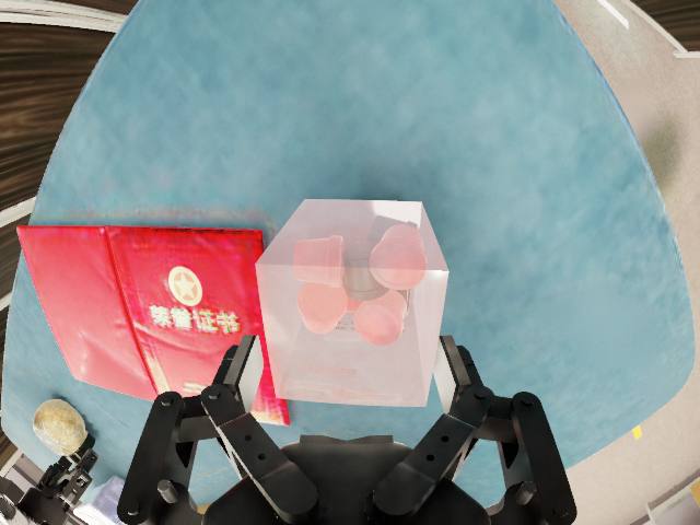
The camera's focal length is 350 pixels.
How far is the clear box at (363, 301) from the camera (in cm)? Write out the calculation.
Physical size ≈ 8.2 cm
Edge pixels: (259, 298), (443, 305)
Apparent size = sqrt((443 - 259)^2 + (305 - 298)^2) = 184 px
Depth = focal length * physical size / apparent size = 350 * 8.2 / 184 = 15.6 cm
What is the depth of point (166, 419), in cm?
10.7
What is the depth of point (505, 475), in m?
0.108
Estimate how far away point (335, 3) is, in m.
0.188
